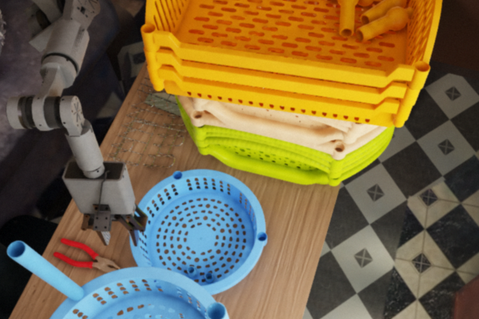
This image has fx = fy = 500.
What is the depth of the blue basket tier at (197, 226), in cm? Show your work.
Real size ≈ 29.3 cm
Opposite edges: (139, 203), (261, 251)
Apparent size = √((261 − 139)² + (251 − 203)²) = 131 px
Depth = focal length × real size ÷ apparent size = 500 × 29.3 ÷ 131 = 111.8 cm
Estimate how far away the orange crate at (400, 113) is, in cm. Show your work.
Real size ≈ 43.8 cm
Opposite edges: (150, 78), (409, 115)
Apparent size = √((409 − 150)² + (115 − 78)²) = 262 px
Depth = focal length × real size ÷ apparent size = 500 × 43.8 ÷ 262 = 83.6 cm
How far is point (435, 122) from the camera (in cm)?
213.3
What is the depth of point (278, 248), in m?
1.134
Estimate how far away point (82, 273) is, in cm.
111.1
